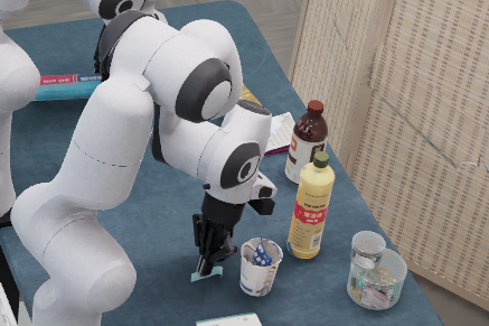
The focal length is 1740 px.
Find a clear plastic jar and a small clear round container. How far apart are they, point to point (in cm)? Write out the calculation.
Clear plastic jar: pixel (356, 288), depth: about 317.7 cm
Small clear round container: pixel (375, 263), depth: about 316.3 cm
Offset in the image plane: about 5.7 cm
Depth offset = 317.7 - 316.3 = 1.4 cm
Distance = sqrt(offset in the image plane^2 + depth offset^2) = sqrt(5.7^2 + 1.4^2) = 5.9 cm
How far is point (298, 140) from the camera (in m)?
3.353
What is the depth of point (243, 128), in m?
2.982
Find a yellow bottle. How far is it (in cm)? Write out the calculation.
Pixel: (307, 236)
Edge pixels: (294, 207), (326, 214)
Apparent size = sqrt((326 - 294)^2 + (214 - 207)^2) = 33 px
Physical size: about 6.1 cm
Depth = focal length * physical size / apparent size = 1740 * 6.1 / 33 = 321.6 cm
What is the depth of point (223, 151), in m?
2.940
